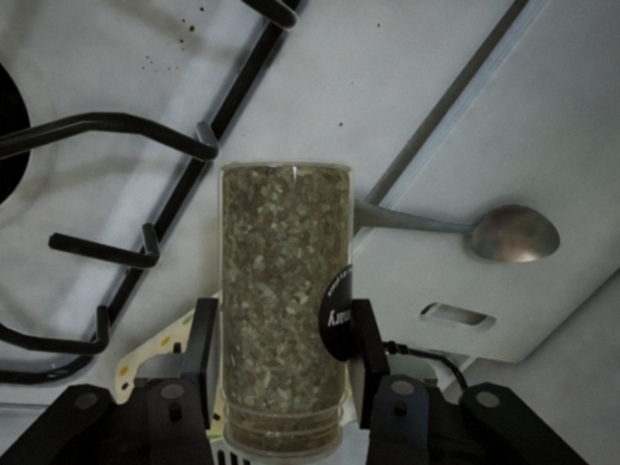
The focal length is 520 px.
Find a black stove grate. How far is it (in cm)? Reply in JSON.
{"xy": [282, 10], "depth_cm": 18.2}
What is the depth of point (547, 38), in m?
0.258
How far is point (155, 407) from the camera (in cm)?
12.2
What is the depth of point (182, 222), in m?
0.259
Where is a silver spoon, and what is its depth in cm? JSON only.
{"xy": [499, 227], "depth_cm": 34.2}
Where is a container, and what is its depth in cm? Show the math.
Location: (268, 338)
Endpoints: (285, 157), (285, 457)
Size in pixels = 457 - 157 = 300 px
Physical size ≈ 8.6 cm
Distance = focal length * physical size / size in pixels = 520 * 8.6 / 300 = 14.9 cm
